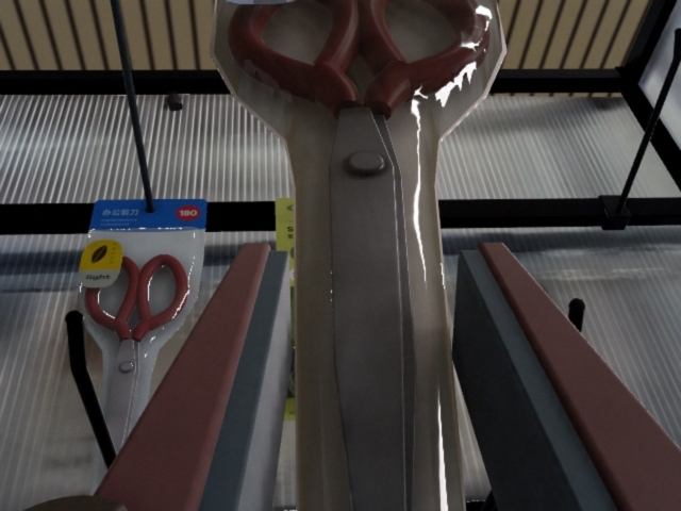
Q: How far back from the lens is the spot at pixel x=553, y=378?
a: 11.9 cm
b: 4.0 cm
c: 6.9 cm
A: c: 6.9 cm
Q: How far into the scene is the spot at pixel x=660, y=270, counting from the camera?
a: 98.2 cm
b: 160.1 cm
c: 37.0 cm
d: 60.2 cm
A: d: 60.2 cm
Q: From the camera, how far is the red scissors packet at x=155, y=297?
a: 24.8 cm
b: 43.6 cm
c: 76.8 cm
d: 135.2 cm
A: b: 43.6 cm
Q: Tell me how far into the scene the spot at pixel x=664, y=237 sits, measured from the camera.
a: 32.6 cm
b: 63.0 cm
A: b: 63.0 cm
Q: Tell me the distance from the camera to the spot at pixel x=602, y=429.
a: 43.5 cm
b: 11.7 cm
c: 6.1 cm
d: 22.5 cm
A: c: 6.1 cm
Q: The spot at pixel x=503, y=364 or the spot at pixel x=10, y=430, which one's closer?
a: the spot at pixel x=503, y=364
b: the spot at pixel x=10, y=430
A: a: the spot at pixel x=503, y=364
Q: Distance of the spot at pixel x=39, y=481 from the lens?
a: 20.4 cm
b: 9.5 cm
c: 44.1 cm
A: c: 44.1 cm
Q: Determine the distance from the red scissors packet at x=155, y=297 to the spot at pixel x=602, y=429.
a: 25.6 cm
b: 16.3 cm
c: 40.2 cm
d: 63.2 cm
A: c: 40.2 cm
